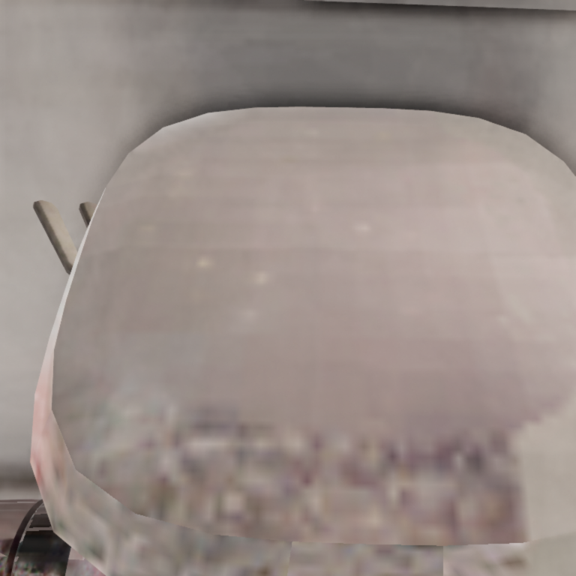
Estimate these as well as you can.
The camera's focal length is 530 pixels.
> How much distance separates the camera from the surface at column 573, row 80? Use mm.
62 mm.
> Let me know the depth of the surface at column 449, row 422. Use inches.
1.4 in.
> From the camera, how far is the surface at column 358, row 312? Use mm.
40 mm.
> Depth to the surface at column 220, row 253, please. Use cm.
4.4 cm.
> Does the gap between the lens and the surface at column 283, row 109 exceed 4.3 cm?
Yes.
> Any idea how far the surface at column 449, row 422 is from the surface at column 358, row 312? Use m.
0.010 m.
